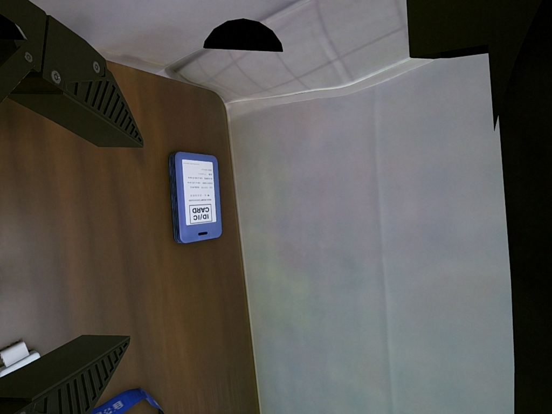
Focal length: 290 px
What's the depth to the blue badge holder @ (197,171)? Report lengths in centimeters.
37.4
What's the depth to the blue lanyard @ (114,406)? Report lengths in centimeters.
28.7
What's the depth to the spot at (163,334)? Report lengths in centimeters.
34.3
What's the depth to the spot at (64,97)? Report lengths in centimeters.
11.5
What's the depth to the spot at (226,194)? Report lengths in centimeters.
43.6
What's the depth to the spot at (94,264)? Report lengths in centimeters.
28.7
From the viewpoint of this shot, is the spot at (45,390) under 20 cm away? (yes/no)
yes
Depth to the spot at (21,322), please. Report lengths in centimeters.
24.1
